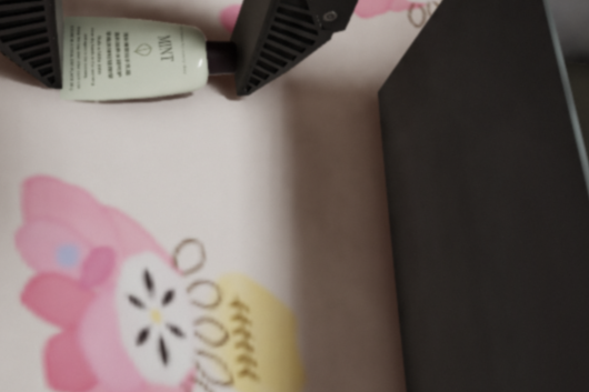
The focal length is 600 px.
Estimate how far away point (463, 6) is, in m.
0.184
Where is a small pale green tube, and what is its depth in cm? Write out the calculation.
Location: (135, 59)
Edges: (63, 58), (206, 58)
Span in the image = 206 − 63 = 143 px
Physical span ≈ 5.0 cm
Depth = focal length × physical span / span in the image = 600 × 5.0 / 143 = 21.0 cm
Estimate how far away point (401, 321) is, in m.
0.212
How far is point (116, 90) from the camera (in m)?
0.208
